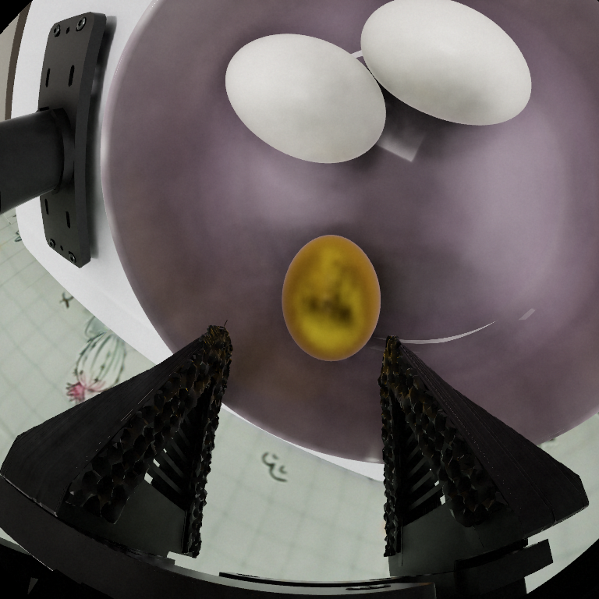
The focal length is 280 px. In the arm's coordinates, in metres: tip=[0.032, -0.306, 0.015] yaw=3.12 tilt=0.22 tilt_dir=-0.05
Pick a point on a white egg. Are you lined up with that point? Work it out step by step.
White egg: at (274, 97)
Going straight down, the gripper lands at: (313, 326)
Error right in the picture ≈ -0.017 m
Error up in the picture ≈ 0.079 m
Picture right, in the arm's axes = (cos(yaw), sin(yaw)) = (cos(3.12), sin(3.12)) = (-1.000, 0.022)
Picture up, in the arm's axes = (-sin(yaw), cos(yaw)) = (-0.022, -1.000)
Move = error right × picture right + error up × picture up = -0.017 × (-1.000, 0.022) + 0.079 × (-0.022, -1.000) = (0.015, -0.079) m
Goal = tip + move = (0.032, -0.306) + (0.015, -0.079) = (0.047, -0.385) m
Length of the move = √(0.015² + (-0.079)²) = 0.080 m
Lined up (within 0.02 m)? 0.080 ≥ 0.02, so no
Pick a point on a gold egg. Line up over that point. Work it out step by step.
Gold egg: at (342, 316)
Going straight down, the gripper lands at: (313, 326)
Error right in the picture ≈ 0.010 m
Error up in the picture ≈ 0.006 m
Picture right, in the arm's axes = (cos(yaw), sin(yaw)) = (cos(3.12), sin(3.12)) = (-1.000, 0.022)
Picture up, in the arm's axes = (-sin(yaw), cos(yaw)) = (-0.022, -1.000)
Move = error right × picture right + error up × picture up = 0.010 × (-1.000, 0.022) + 0.006 × (-0.022, -1.000) = (-0.010, -0.006) m
Goal = tip + move = (0.032, -0.306) + (-0.010, -0.006) = (0.022, -0.312) m
Length of the move = √((-0.010)² + (-0.006)²) = 0.012 m
Lined up to begin with (within 0.02 m)? 0.012 < 0.02, so yes
